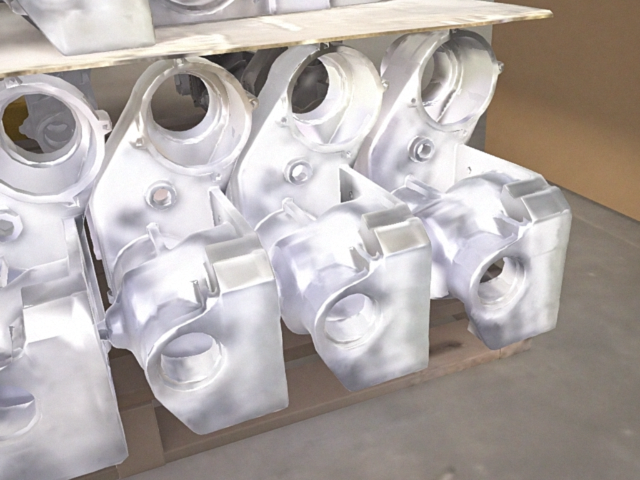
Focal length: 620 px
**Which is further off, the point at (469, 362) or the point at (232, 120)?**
point at (469, 362)

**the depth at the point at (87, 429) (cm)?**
56.2

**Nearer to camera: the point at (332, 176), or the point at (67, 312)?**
point at (67, 312)

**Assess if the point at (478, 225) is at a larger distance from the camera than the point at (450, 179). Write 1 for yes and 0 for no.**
0

